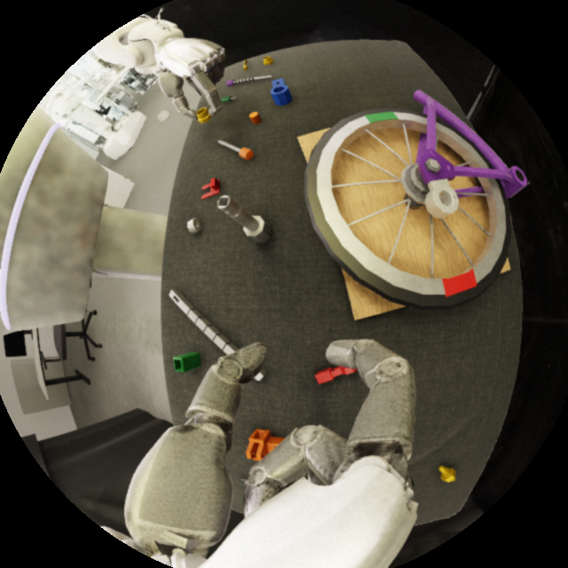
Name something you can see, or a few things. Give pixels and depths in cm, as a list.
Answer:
- shaft [256,224]: 24.7 cm
- bicycle wheel [396,195]: 22.9 cm
- bar [212,330]: 28.2 cm
- handle [192,360]: 27.7 cm
- lever [328,375]: 23.0 cm

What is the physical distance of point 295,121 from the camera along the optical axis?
0.291 m

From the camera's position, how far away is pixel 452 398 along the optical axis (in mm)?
190

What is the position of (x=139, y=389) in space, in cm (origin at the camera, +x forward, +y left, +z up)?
(134.3, 123.6, -90.1)

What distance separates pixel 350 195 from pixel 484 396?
0.351 m

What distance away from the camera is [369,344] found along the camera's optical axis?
0.337ft

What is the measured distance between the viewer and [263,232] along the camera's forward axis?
0.837 ft

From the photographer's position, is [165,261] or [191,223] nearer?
[191,223]

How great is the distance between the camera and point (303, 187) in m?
0.276

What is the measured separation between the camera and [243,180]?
0.305 m

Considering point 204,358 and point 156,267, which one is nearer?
point 204,358

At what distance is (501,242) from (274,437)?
0.395 m

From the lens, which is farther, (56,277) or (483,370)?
(483,370)

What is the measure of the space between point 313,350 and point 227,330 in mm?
125

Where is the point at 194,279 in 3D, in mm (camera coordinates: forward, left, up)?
(314, 142, 8)

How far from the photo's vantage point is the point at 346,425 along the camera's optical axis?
229mm

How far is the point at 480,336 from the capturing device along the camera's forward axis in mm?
187

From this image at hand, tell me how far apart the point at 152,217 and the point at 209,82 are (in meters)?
0.318
